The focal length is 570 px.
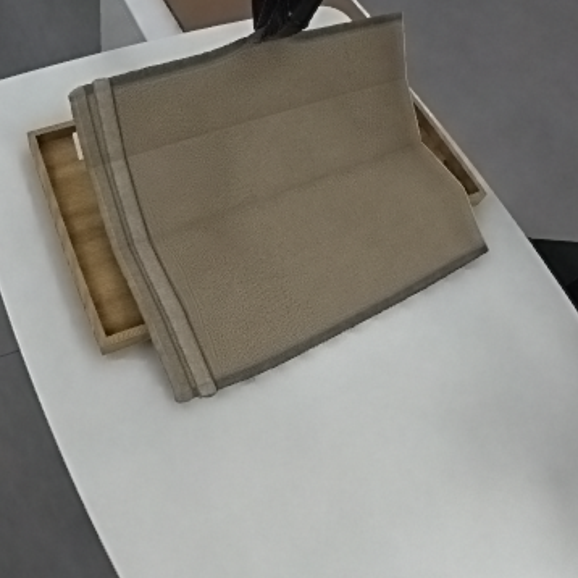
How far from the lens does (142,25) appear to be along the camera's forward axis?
1.145 metres

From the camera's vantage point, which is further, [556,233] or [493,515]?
[556,233]

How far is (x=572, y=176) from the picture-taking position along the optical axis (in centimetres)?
194.3

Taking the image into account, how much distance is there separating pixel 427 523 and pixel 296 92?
1.535 feet

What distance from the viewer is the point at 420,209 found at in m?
0.631

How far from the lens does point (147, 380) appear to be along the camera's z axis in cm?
51.2

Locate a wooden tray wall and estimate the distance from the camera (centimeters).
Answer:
(94, 325), 49.3 centimeters

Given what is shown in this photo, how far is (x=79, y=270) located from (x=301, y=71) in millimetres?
313

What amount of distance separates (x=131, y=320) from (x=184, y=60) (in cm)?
25.6

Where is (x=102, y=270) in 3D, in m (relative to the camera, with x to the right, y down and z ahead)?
(-0.181, -0.015, 0.534)

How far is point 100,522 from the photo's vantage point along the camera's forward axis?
44.8cm

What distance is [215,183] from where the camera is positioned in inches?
22.53

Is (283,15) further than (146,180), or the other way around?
(146,180)

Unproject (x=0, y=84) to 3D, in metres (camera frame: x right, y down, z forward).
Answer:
(-0.353, -0.242, 0.599)

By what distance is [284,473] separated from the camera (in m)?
0.509

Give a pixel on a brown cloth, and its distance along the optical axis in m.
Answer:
[257, 155], 0.590 m

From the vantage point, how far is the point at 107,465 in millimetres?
470

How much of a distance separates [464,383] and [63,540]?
94.8 cm

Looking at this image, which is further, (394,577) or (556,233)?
(556,233)
